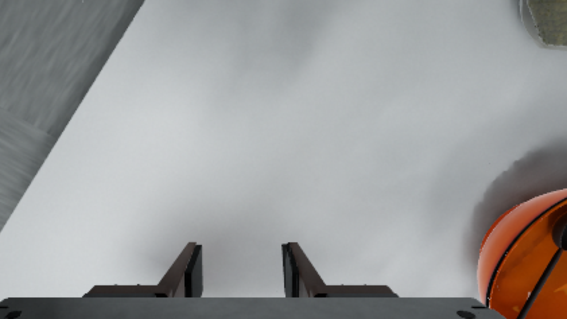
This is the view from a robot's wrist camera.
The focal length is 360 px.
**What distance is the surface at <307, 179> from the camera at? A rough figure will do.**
Maybe 35 cm.

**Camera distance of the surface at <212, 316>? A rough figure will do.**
Approximately 9 cm.

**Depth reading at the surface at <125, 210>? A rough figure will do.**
That's 31 cm.

